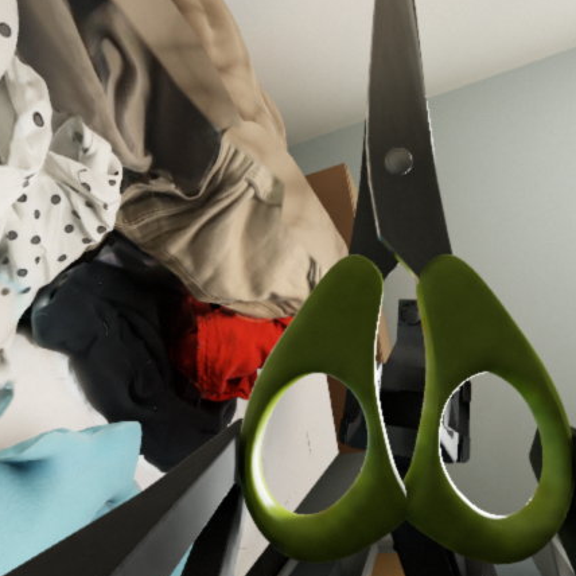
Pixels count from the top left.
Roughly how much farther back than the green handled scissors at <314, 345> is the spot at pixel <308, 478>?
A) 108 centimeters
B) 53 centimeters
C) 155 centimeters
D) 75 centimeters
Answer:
B) 53 centimeters
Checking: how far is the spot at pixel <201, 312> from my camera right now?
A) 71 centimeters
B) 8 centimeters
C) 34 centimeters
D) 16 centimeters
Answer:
C) 34 centimeters
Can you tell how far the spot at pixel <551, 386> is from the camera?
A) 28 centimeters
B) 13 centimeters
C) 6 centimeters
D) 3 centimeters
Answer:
C) 6 centimeters
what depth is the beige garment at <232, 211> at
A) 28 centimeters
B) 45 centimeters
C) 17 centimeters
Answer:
A) 28 centimeters
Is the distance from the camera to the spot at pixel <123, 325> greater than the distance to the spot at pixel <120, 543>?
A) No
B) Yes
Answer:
B) Yes
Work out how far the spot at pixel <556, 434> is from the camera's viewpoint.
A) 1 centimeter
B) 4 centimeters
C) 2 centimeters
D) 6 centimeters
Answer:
D) 6 centimeters
